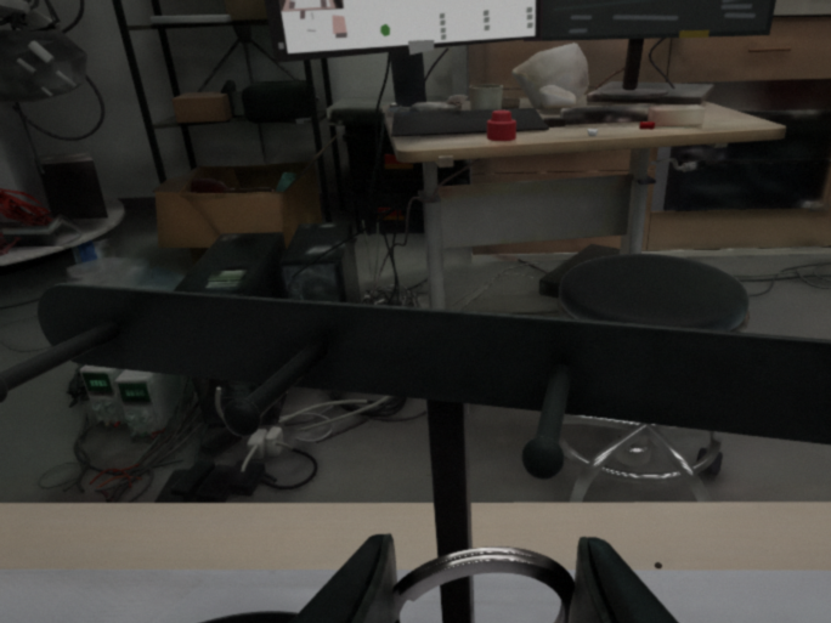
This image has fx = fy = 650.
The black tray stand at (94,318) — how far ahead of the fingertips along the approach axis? Approximately 9.7 centimeters.
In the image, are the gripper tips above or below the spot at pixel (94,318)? Below.
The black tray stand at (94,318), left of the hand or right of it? Left.
